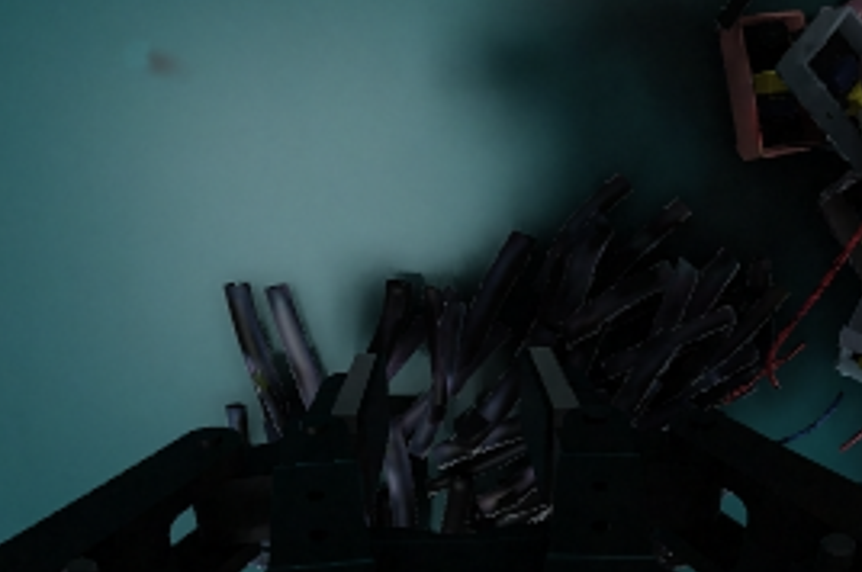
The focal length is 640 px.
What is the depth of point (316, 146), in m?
0.198
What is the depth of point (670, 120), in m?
0.194
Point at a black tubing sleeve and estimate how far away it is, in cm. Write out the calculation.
Location: (570, 294)
Edges: (555, 327), (601, 215)
Apparent size = sqrt((601 - 555)**2 + (327 - 215)**2) = 121 px
Real size ~ 3.7 cm
Depth = focal length * real size / apparent size = 640 * 3.7 / 121 = 19.6 cm
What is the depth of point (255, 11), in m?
0.193
